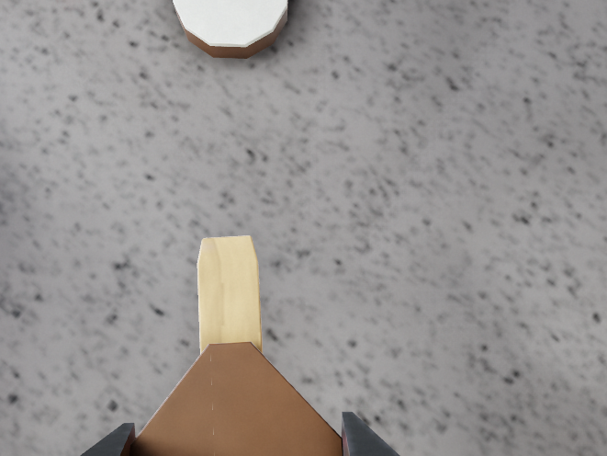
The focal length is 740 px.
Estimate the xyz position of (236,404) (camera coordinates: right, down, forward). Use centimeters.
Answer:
(-0.9, 2.4, 10.2)

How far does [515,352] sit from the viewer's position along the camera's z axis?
16.2cm

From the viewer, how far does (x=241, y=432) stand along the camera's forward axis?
10.1 centimetres

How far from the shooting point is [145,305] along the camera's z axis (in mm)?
162

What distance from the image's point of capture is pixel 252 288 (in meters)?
0.108

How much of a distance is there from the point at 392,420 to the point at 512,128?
0.236 ft

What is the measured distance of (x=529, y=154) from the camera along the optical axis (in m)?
0.171

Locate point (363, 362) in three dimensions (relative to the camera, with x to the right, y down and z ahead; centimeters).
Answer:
(1.3, 2.9, 16.0)

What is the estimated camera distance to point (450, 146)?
171 mm

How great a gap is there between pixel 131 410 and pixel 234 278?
0.210ft

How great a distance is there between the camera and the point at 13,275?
162 millimetres

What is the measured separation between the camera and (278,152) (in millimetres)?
169

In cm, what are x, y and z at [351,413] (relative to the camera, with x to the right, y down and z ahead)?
(0.7, 2.6, 10.3)

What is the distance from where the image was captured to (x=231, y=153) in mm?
169

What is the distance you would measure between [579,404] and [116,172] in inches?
4.50

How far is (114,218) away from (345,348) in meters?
0.059

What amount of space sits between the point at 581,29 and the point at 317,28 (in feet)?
0.206

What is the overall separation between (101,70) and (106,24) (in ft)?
0.038
